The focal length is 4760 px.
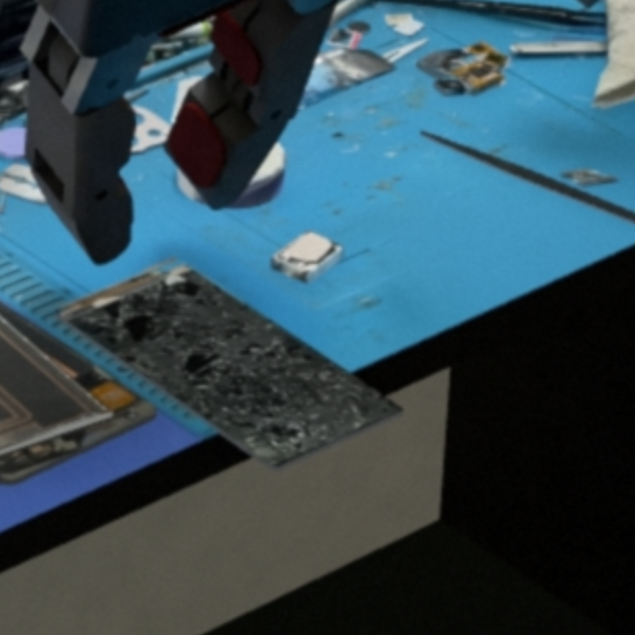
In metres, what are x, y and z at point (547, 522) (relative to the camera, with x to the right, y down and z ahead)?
(0.147, 0.131, 3.048)

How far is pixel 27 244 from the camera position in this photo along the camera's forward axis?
2019 millimetres

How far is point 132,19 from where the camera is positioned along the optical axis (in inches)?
71.18

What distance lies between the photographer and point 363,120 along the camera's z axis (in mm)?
2120

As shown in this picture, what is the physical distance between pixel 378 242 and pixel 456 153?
0.085 meters

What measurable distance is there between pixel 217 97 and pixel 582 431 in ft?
3.497

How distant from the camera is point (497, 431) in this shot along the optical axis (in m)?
3.056

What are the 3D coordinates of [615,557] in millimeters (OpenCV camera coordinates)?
(188, 152, 3007)

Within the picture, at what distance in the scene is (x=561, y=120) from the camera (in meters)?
2.128

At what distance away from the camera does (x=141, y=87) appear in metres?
2.136

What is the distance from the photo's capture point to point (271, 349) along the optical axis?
6.412ft

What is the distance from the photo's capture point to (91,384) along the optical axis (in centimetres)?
192.6

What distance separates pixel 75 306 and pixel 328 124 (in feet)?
0.633

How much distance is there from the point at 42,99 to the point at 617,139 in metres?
0.344
